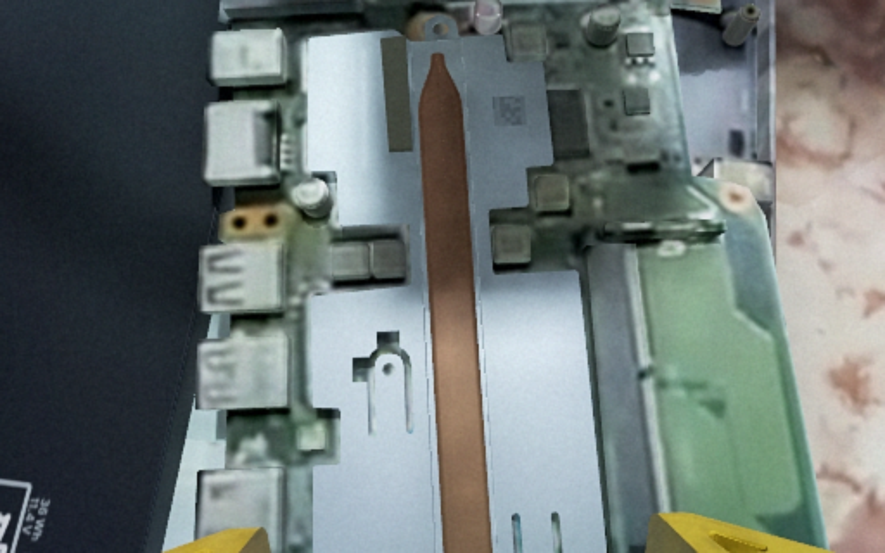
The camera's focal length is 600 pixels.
The lateral offset of the silver heatsink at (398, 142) from the gripper fingertips is 1.0 centimetres left.
Ignoring sideways offset, the silver heatsink is ahead of the fingertips along the gripper's axis by 4.8 centimetres.
Laterally, the point at (742, 398) lies away from the gripper tips by 5.2 centimetres right.
The side offset from the fingertips to the point at (311, 306) works out to 2.6 centimetres left.
